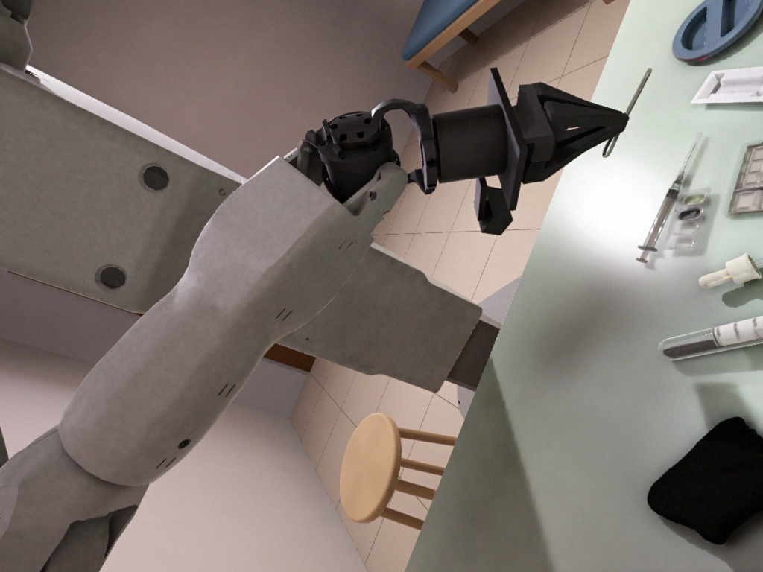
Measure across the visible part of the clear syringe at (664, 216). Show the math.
Real size ≈ 8.7 cm
Edge pixels: (639, 262), (680, 189)
Size in the image = √((680 − 639)² + (262 − 189)²) = 84 px
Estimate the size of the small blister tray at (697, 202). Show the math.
Real size ≈ 6.3 cm
Edge pixels: (678, 249), (695, 189)
Size in the image = √((695 − 678)² + (249 − 189)²) = 62 px
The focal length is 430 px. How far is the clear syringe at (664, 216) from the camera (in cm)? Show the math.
Distance = focal length × real size / size in the image = 430 × 8.7 / 84 = 44.5 cm
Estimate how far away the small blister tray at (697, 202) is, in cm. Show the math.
Distance = focal length × real size / size in the image = 430 × 6.3 / 62 = 43.7 cm
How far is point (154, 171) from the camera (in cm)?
51.9
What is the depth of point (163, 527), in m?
1.589
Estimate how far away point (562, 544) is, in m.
0.419
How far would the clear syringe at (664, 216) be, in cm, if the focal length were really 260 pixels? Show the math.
Distance = focal length × real size / size in the image = 260 × 8.7 / 84 = 26.9 cm
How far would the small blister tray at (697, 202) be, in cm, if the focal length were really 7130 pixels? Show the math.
Distance = focal length × real size / size in the image = 7130 × 6.3 / 62 = 724.5 cm
